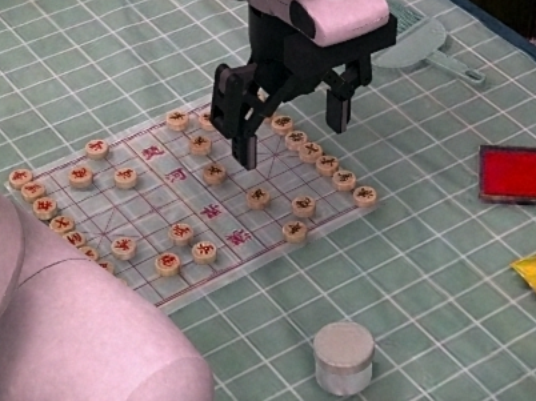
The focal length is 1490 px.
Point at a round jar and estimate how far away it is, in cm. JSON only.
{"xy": [352, 388], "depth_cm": 135.0}
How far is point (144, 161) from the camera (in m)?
1.616
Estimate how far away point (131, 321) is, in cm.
90.0
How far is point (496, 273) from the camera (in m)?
1.495
